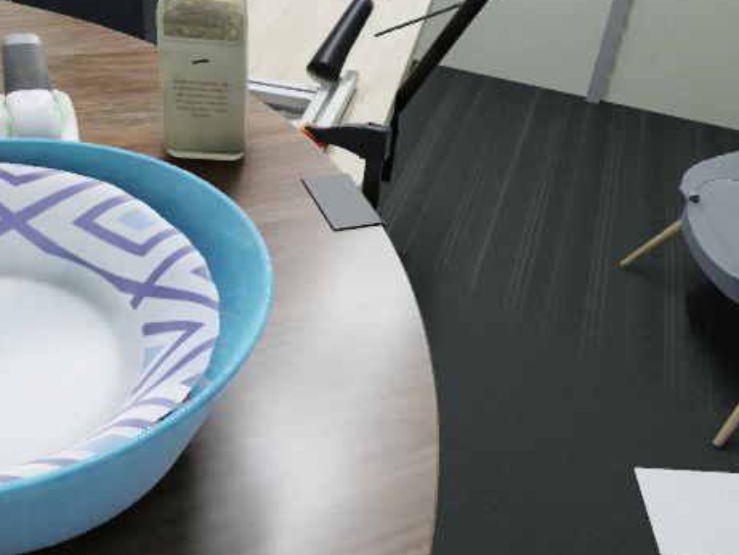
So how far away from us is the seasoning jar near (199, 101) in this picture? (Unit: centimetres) 43.9
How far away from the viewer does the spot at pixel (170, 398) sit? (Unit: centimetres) 25.1
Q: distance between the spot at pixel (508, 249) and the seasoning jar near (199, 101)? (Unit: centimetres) 189.4
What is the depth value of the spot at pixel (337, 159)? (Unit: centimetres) 98.2
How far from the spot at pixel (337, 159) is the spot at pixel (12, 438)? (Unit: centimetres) 74.3
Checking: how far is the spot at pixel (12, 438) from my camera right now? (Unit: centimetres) 26.7
